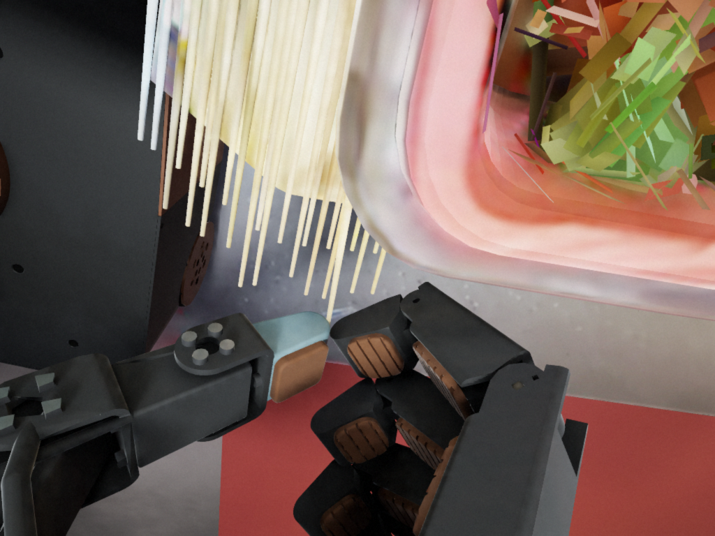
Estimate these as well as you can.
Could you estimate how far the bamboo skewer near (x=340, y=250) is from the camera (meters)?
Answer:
Around 0.119 meters.
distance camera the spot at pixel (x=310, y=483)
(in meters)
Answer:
Around 1.095 meters.
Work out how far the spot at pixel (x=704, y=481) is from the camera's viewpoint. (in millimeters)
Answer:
Around 1104 millimeters.
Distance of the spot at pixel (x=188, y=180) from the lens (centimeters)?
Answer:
Around 46.2 centimeters.
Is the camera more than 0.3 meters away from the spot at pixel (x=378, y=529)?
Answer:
No.
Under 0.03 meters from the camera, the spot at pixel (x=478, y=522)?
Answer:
No.
